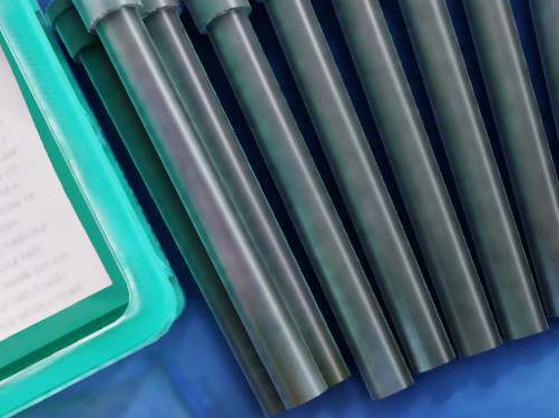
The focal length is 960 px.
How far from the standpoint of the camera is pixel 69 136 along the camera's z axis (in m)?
0.380

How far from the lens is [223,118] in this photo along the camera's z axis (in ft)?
1.672

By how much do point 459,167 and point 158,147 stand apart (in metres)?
0.156

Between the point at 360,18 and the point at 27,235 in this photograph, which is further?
the point at 360,18

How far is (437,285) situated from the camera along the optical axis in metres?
0.495

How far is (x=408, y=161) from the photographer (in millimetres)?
496

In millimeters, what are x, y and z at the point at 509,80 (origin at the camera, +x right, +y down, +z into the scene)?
(120, -67, 497)

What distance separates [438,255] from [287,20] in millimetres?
147

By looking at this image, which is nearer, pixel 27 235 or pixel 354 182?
pixel 27 235

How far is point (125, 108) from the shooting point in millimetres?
508

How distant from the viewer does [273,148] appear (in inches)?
19.76

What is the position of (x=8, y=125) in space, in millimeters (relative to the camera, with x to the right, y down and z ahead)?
(-109, -34, 391)

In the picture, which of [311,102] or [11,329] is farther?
[311,102]

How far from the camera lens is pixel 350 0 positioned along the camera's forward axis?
50.7cm

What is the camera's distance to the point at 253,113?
0.506 meters

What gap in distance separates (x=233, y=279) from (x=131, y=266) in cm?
10.9

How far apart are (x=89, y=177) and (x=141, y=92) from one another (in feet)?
0.377

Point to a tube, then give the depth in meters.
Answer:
[281,137], 0.501 meters
